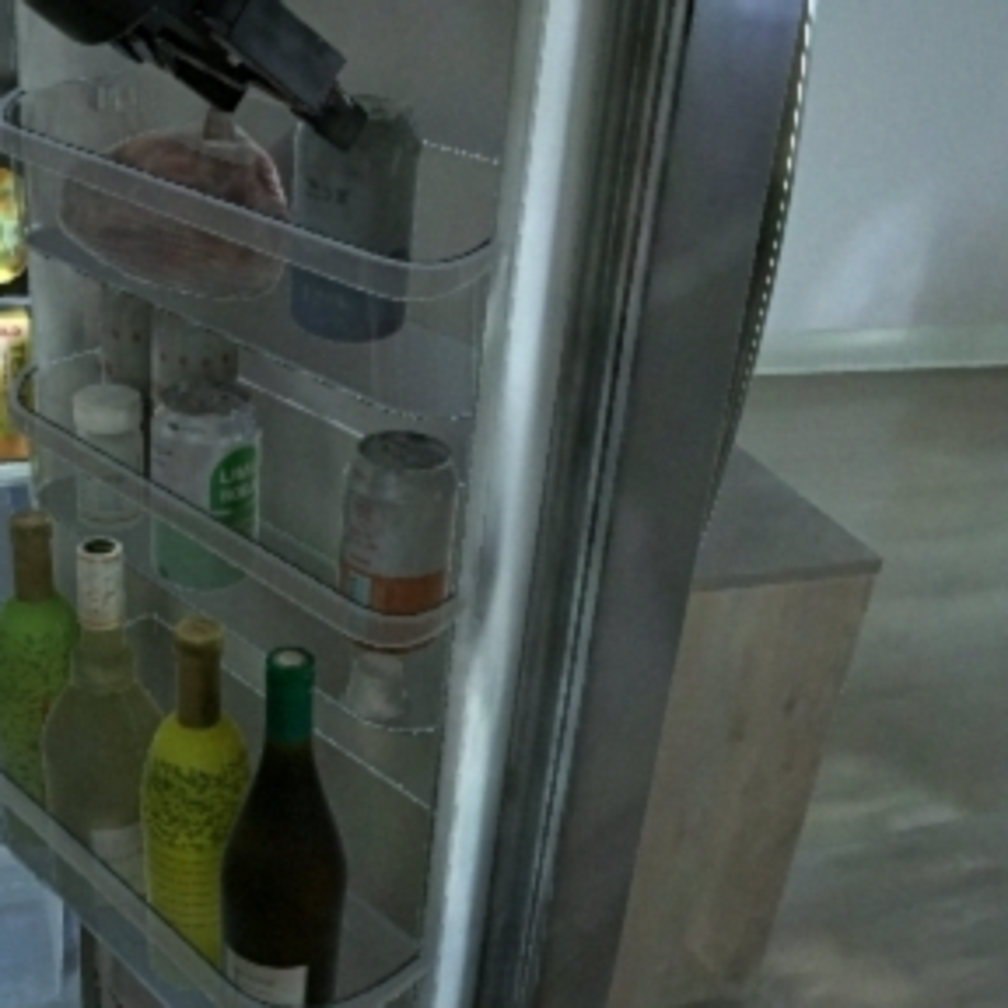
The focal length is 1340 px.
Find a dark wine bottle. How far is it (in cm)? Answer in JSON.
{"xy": [292, 964], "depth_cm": 78.4}
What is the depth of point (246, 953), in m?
0.79
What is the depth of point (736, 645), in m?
1.45
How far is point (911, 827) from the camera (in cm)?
210.7
